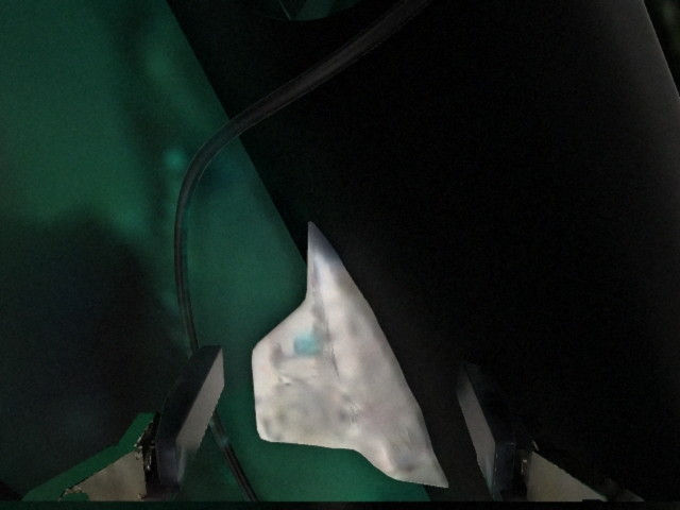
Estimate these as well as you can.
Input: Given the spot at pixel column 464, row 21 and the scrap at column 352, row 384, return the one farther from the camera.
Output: scrap at column 352, row 384
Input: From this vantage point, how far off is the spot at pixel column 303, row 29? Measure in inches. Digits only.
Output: 5
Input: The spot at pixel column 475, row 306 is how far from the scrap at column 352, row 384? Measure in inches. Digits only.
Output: 3
